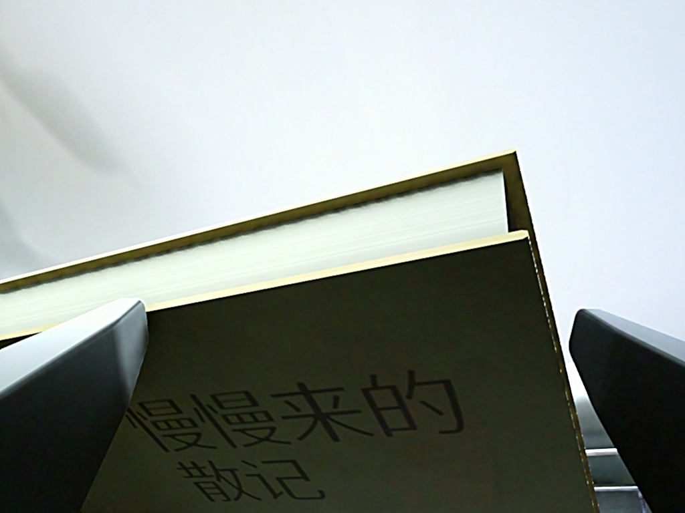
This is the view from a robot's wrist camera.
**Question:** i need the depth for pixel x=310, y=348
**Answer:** 104 mm, roughly.

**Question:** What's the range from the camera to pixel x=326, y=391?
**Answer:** 111 mm, roughly.

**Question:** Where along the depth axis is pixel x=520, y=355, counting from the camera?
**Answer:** It's roughly 94 mm from the lens.

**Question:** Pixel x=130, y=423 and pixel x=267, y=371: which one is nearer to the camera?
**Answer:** Pixel x=267, y=371 is nearer.

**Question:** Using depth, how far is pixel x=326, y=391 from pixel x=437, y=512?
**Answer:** roughly 50 mm

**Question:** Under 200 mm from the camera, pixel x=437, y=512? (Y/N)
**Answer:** Y

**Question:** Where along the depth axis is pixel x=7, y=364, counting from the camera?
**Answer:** I'd estimate 71 mm.

